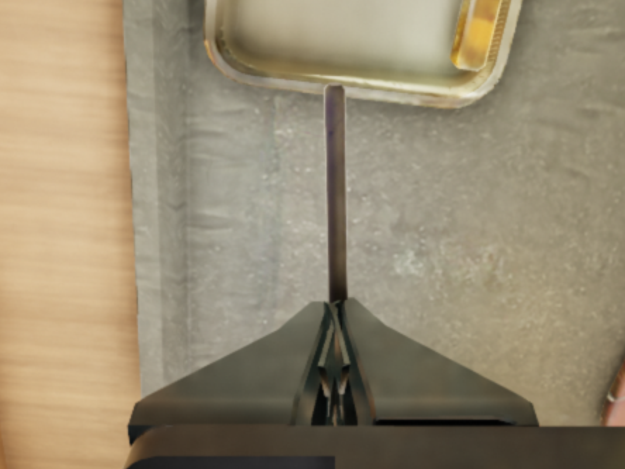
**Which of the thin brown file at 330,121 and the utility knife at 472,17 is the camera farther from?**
The utility knife is further.

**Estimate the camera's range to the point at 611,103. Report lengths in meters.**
The camera is 0.231 m from the point at 611,103.

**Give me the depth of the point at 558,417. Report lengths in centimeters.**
Around 29.5 cm.

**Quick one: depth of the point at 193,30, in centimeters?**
Its depth is about 22.5 cm.

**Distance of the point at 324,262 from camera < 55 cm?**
yes

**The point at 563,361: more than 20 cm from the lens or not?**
yes

